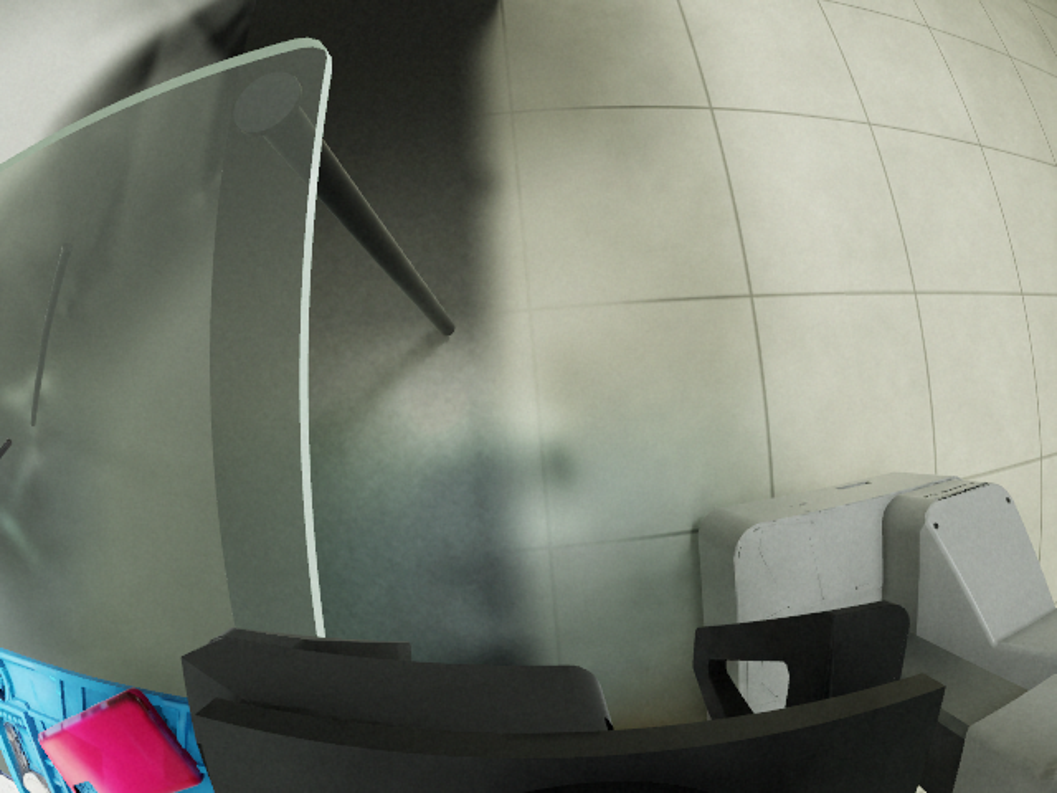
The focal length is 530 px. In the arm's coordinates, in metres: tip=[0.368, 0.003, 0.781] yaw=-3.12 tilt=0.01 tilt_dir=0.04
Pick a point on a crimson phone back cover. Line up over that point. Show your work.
Crimson phone back cover: at (121, 755)
Going straight down, the gripper lands at: (538, 473)
Offset right in the image ≈ -0.275 m
Offset up in the image ≈ -0.147 m
Image right, in the arm's axes = (cos(yaw), sin(yaw)) = (cos(-3.12), sin(-3.12)) = (-1.000, -0.022)
Image up, in the arm's axes = (-sin(yaw), cos(yaw)) = (0.022, -1.000)
Move = offset right * image right + offset up * image up = -0.275 * (-1.000, -0.022) + (-0.147) * (0.022, -1.000) = (0.272, 0.153) m
Target = tip + move = (0.368, 0.003) + (0.272, 0.153) = (0.640, 0.156) m
Distance to move = sqrt(0.272^2 + 0.153^2) = 0.312 m
Lined up to begin with (within 0.02 m)? 0.312 >= 0.02, so no
